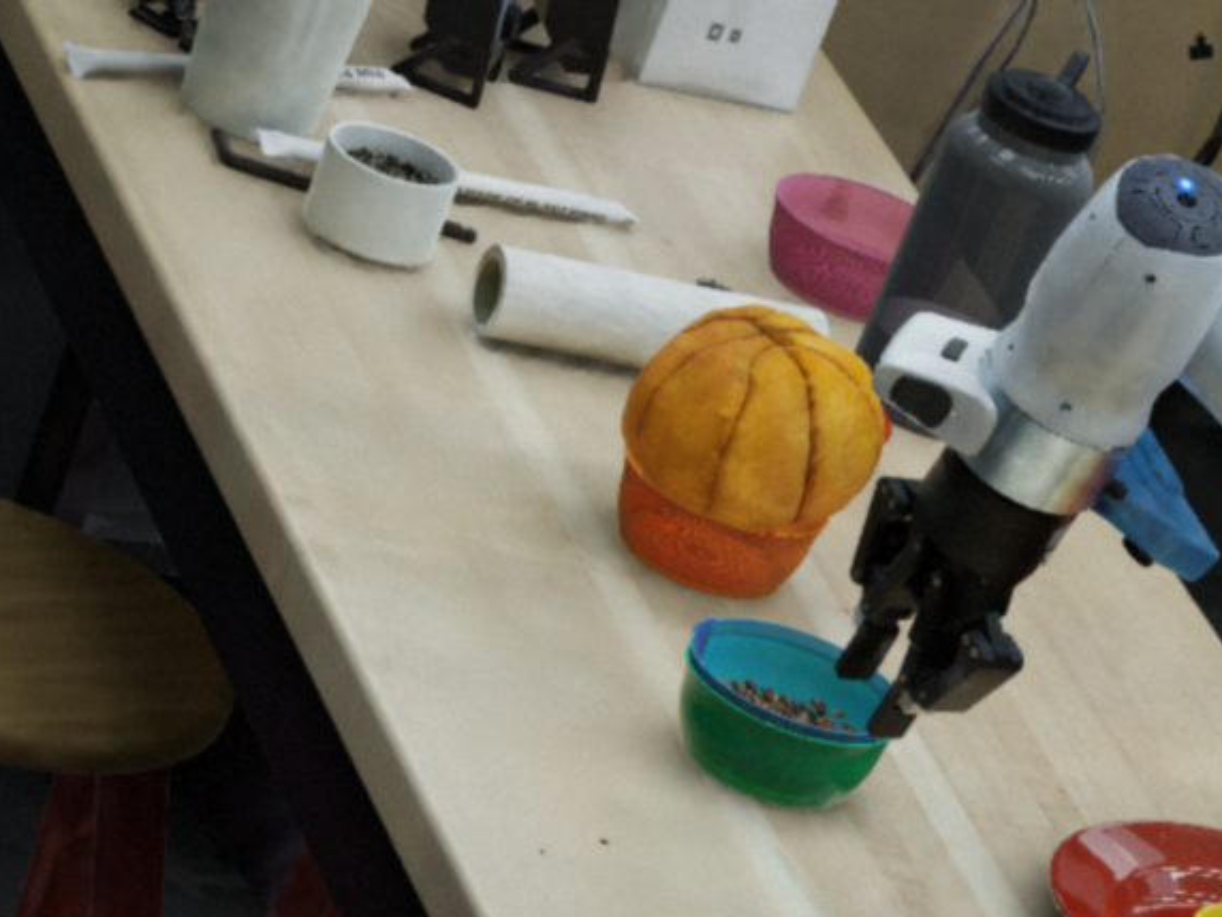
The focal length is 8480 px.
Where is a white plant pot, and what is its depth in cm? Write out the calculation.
Location: (398, 187)
Edges: (314, 172), (446, 219)
Apparent span = √((446 - 314)² + (219 - 172)²) = 140 px
True span ≈ 8.0 cm
Depth = focal length · true span / apparent span = 8480 · 8.0 / 140 = 484.6 cm
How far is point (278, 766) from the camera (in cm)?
448.1
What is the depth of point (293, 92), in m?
4.945
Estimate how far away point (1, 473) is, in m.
5.790
